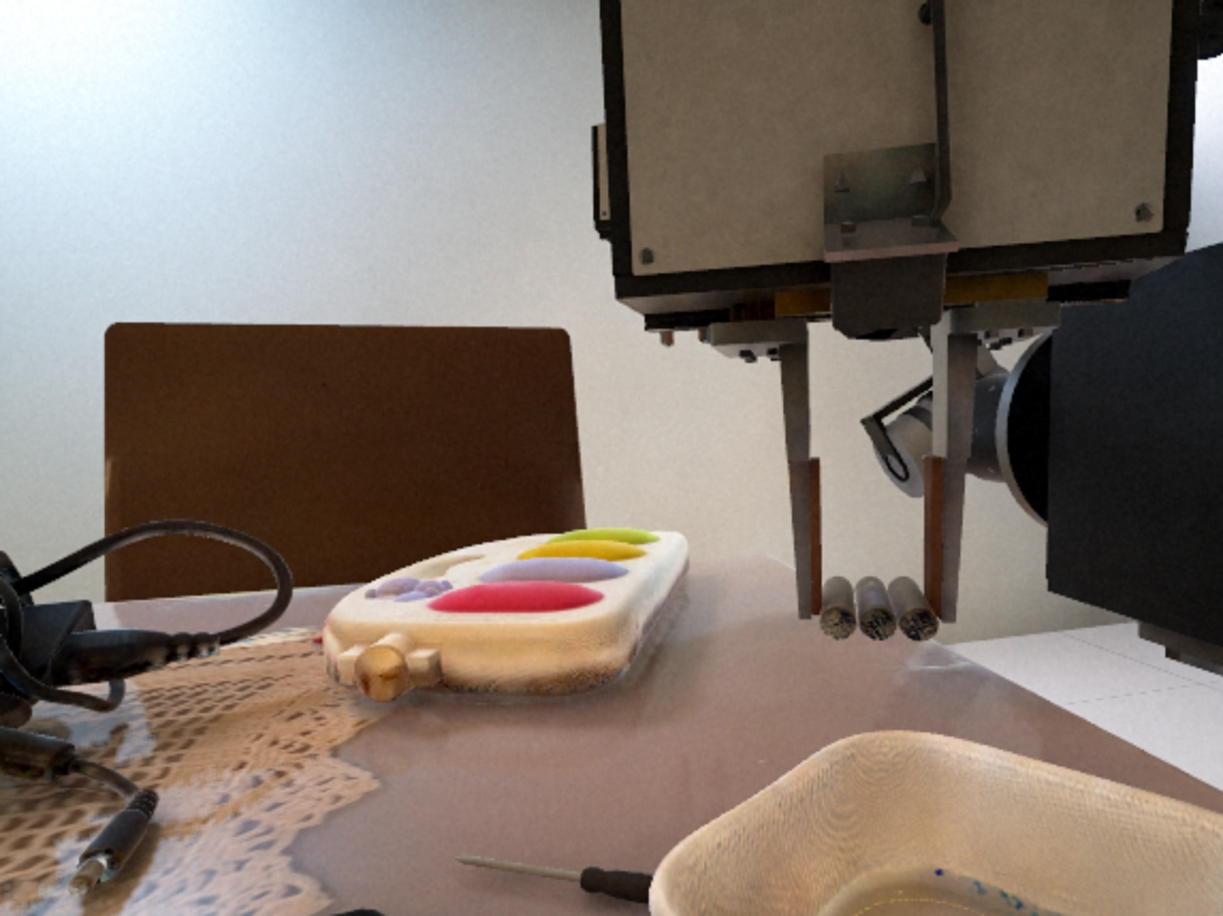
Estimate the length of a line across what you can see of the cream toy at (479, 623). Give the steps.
Real size ≈ 17.6 cm
Edge pixels: (311, 643), (667, 602)
Apparent size = √((667 - 311)² + (643 - 602)²) = 358 px
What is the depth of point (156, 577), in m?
0.64
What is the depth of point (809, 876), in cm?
13.7
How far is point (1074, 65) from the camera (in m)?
0.16
